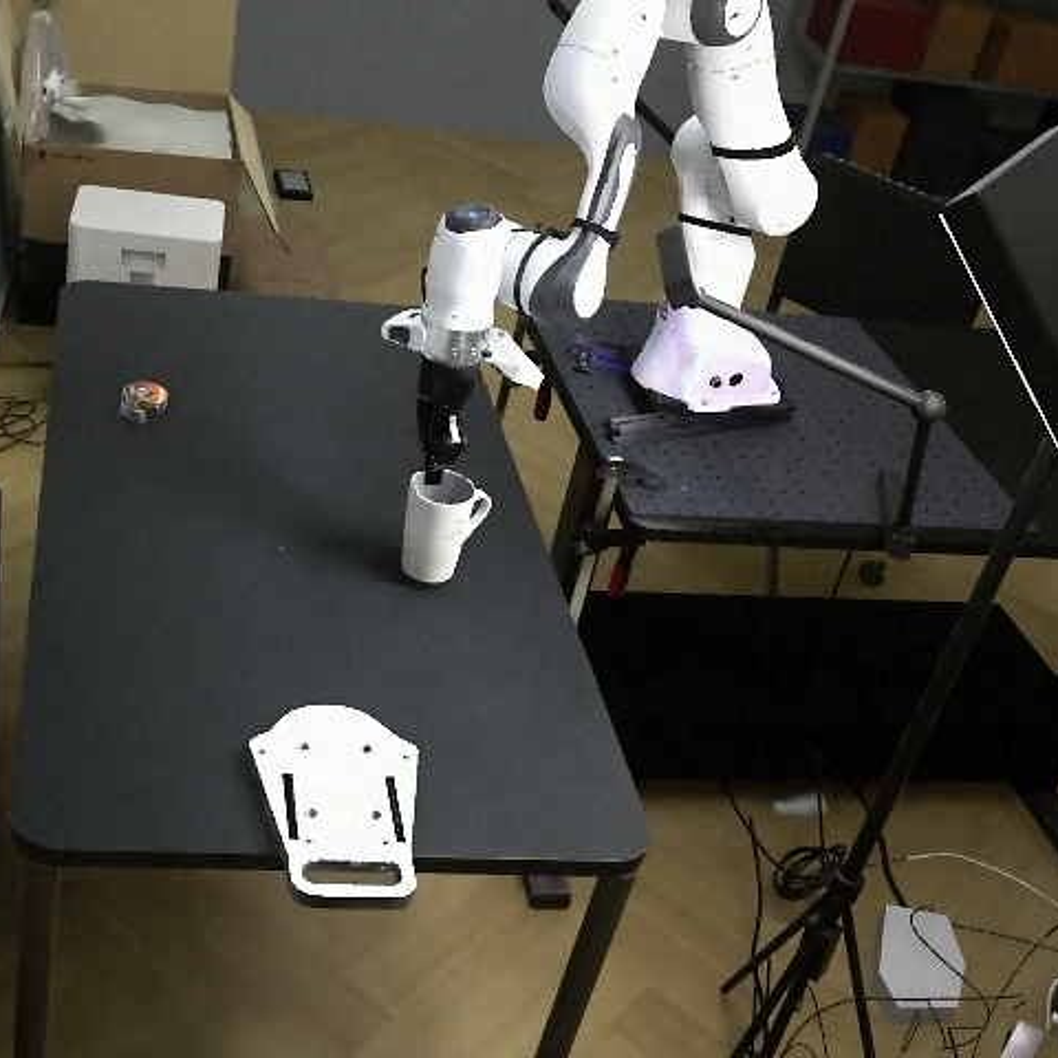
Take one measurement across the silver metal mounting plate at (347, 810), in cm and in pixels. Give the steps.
True span ~ 16.0 cm
Edge pixels: (265, 807), (414, 807)
Span in pixels = 414 - 265 = 149 px
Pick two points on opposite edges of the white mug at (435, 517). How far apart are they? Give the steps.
True span ~ 14.3 cm
Edge pixels: (405, 572), (460, 475)
Span in pixels = sqrt((460 - 405)**2 + (572 - 475)**2) = 112 px
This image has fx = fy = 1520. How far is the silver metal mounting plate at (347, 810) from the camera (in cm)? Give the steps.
Depth = focal length * true span / span in pixels = 1520 * 16.0 / 149 = 163.2 cm
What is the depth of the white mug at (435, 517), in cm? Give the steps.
Depth = focal length * true span / span in pixels = 1520 * 14.3 / 112 = 194.1 cm
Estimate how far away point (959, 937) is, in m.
2.645
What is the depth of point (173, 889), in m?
2.491
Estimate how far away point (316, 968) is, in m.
2.398
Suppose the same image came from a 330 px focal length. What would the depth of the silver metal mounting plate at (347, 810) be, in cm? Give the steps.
Depth = focal length * true span / span in pixels = 330 * 16.0 / 149 = 35.4 cm
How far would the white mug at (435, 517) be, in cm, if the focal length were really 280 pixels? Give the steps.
Depth = focal length * true span / span in pixels = 280 * 14.3 / 112 = 35.8 cm
